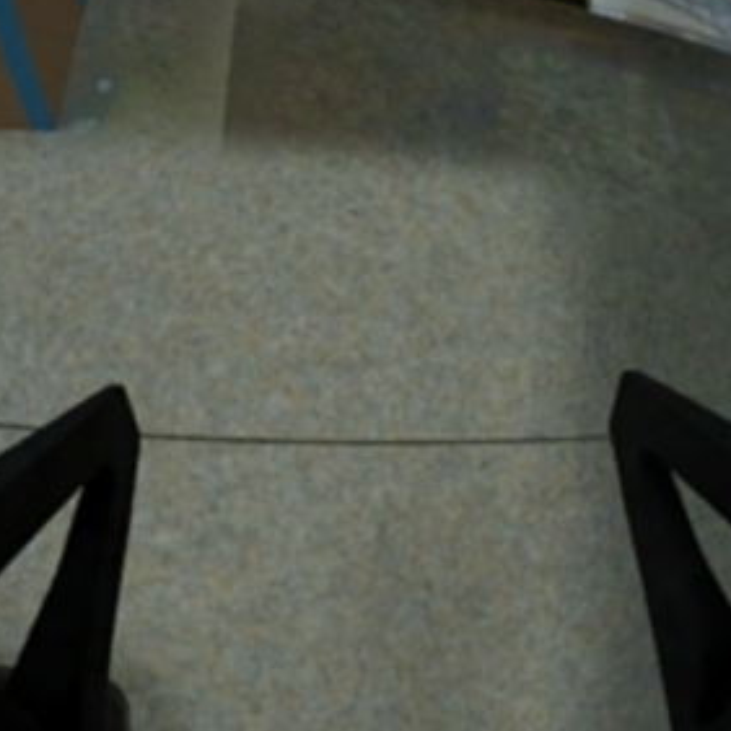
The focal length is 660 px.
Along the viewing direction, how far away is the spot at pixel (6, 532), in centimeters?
Somewhere near 7.3 cm.
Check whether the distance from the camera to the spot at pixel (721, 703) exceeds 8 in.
No
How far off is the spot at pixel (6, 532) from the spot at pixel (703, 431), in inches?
Approximately 3.7 in.
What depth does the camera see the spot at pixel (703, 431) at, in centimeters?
I'd estimate 8.4 cm.
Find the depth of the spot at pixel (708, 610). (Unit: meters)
That's 0.093 m.
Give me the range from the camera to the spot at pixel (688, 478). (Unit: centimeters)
8.8 cm or so.
